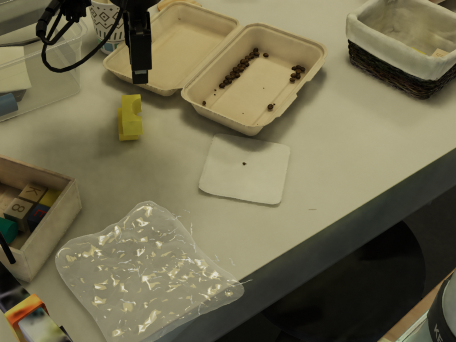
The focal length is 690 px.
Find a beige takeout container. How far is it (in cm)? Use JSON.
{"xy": [206, 54], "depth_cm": 119.1}
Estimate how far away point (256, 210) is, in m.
0.968
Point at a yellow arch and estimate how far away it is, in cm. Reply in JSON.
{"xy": [128, 115], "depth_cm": 102.6}
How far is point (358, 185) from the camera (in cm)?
100.4
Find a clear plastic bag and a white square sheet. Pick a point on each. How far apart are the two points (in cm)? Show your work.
Clear plastic bag: at (148, 283), depth: about 83.8 cm
White square sheet: at (222, 182), depth: about 99.8 cm
Offset across the image: about 15.0 cm
Depth offset = 99.8 - 83.8 = 16.0 cm
Straight-line distance = sqrt(offset across the image^2 + depth offset^2) = sqrt(15.0^2 + 16.0^2) = 21.9 cm
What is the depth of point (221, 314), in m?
0.921
